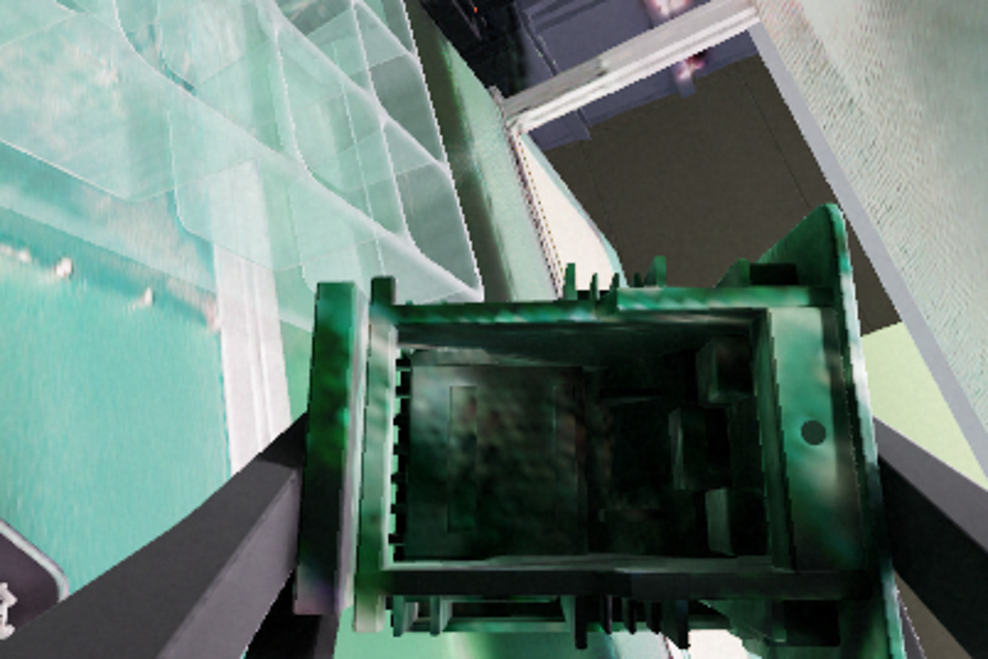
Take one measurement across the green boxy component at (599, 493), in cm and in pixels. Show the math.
Physical size ~ 5.8 cm
Edges: (297, 535), (877, 455)
Apparent size = sqrt((877 - 297)**2 + (535 - 455)**2) = 585 px
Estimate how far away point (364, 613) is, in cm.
8.4
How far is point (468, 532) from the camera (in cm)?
11.2
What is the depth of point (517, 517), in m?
0.114
